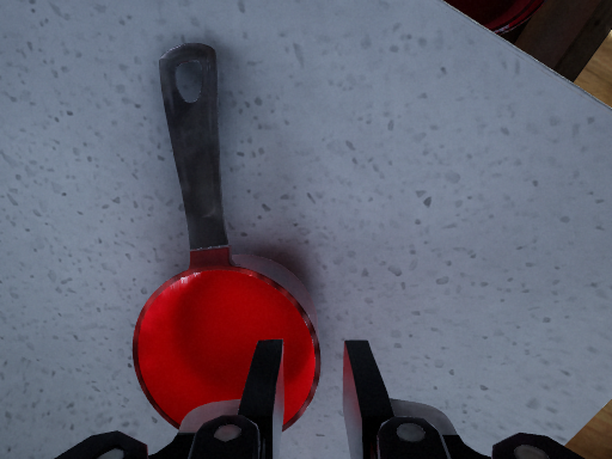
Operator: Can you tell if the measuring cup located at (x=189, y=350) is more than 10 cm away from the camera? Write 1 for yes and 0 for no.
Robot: 1
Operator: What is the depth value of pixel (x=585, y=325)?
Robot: 17.0 cm
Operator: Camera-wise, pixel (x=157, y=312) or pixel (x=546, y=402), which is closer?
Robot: pixel (x=157, y=312)
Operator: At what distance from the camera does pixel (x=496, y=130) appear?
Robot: 15.0 cm
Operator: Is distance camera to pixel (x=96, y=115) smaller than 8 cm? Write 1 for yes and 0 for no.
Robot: 0
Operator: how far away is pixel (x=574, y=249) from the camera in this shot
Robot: 16.1 cm
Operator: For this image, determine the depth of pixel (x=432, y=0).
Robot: 13.9 cm
